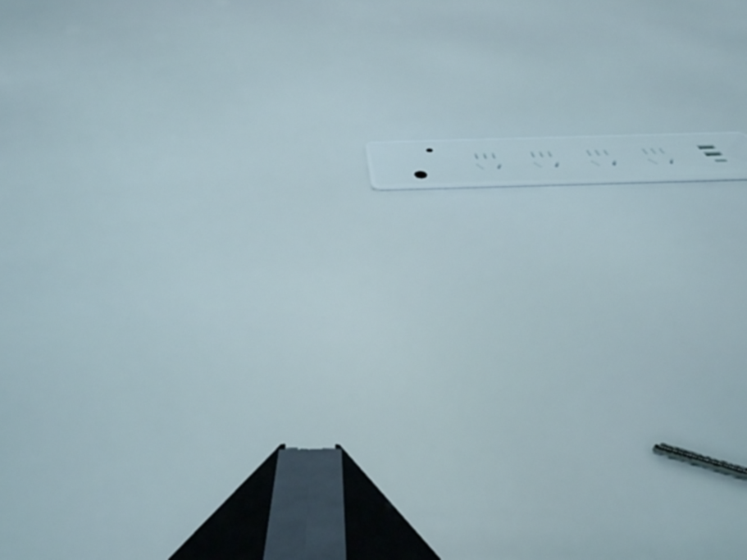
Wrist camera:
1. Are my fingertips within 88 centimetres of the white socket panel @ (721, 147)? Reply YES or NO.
YES
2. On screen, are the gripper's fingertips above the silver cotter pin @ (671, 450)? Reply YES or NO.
NO.
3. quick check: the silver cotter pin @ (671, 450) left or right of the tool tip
Right, as far as I can tell.
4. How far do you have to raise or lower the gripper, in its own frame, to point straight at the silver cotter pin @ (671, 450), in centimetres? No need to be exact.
It's 6 centimetres down.
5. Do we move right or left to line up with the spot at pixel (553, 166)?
Pretty sure it's right.
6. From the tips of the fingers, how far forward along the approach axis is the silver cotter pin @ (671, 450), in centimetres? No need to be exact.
12 centimetres.
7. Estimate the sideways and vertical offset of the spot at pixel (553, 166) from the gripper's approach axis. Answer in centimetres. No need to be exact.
It's 16 centimetres right and 4 centimetres up.
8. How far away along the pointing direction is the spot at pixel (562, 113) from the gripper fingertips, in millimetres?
About 387 millimetres along the axis.
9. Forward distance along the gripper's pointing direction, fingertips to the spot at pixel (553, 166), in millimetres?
Approximately 312 millimetres.
